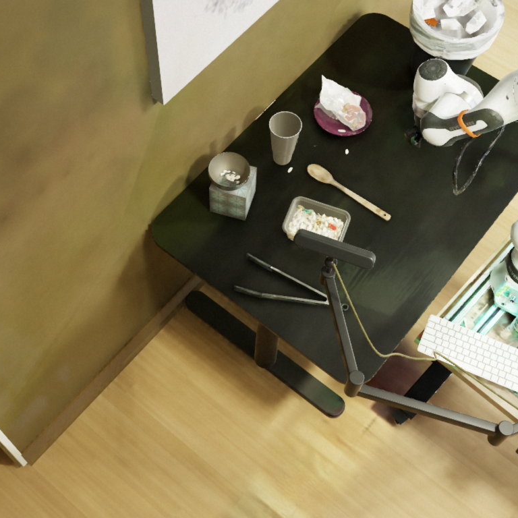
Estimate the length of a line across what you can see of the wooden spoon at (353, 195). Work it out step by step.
Physical size ≈ 30.5 cm
Endpoints: (308, 165), (389, 219)
Apparent size = √((389 − 308)² + (219 − 165)²) = 97 px
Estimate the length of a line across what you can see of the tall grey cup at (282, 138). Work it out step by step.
Physical size ≈ 8.0 cm
Endpoints: (271, 138), (298, 138)
Apparent size = 298 − 271 = 27 px
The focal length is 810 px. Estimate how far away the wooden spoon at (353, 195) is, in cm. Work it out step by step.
Depth = focal length × physical size ÷ apparent size = 810 × 30.5 ÷ 97 = 254.7 cm
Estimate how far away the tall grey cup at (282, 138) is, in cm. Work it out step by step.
Depth = focal length × physical size ÷ apparent size = 810 × 8.0 ÷ 27 = 240.0 cm
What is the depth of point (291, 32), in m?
2.474
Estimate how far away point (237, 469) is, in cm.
280.7
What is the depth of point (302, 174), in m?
2.545
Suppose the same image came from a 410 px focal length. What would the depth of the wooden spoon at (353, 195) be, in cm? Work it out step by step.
Depth = focal length × physical size ÷ apparent size = 410 × 30.5 ÷ 97 = 128.9 cm
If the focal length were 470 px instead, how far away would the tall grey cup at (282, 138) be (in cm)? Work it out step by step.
Depth = focal length × physical size ÷ apparent size = 470 × 8.0 ÷ 27 = 139.3 cm
